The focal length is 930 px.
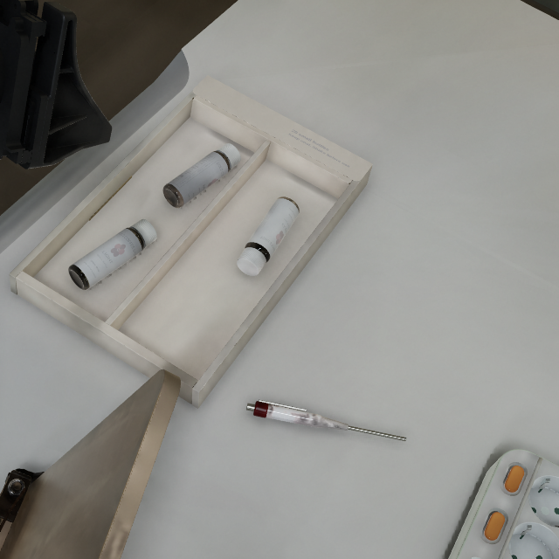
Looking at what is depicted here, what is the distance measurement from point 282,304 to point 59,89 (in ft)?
0.915

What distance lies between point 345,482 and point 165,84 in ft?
1.426

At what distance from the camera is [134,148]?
2.685 feet

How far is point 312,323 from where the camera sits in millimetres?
774

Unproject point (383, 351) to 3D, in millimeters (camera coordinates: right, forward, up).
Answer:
(85, 768, -59)

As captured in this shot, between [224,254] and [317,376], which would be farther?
[224,254]

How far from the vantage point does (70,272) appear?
75.4 cm

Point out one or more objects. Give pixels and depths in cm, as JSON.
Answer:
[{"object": "voltage tester", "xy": [318, 420], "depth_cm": 71.5}, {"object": "small bottle", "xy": [198, 171], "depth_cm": 81.5}]

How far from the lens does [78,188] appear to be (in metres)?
0.821

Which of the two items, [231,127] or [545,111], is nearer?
[231,127]

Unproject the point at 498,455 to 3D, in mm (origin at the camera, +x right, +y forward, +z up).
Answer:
(171, 729, -138)

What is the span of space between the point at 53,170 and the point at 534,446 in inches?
18.84

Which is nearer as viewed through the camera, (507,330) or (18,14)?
(18,14)

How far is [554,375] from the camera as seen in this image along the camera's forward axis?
2.549ft

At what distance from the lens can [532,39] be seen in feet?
3.322

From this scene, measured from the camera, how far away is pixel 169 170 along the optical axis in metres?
0.843

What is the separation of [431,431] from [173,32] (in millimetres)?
1452

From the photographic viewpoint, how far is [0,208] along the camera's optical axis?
167.6cm
